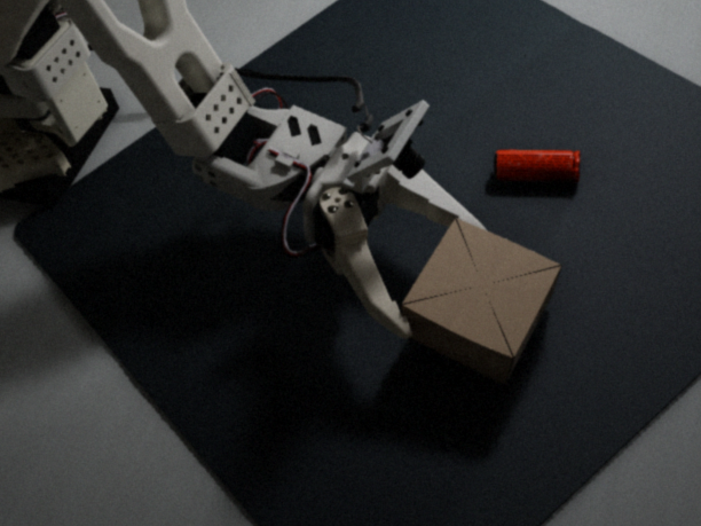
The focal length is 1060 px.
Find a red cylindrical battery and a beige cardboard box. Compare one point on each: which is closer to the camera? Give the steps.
Red cylindrical battery: at (521, 165), depth ≈ 65.7 cm
Beige cardboard box: at (494, 318), depth ≈ 56.1 cm
Comparison: 56.1 < 65.7
Closer to the camera: beige cardboard box
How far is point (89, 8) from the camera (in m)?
0.554
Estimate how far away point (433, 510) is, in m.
0.546
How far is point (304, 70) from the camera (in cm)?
77.9
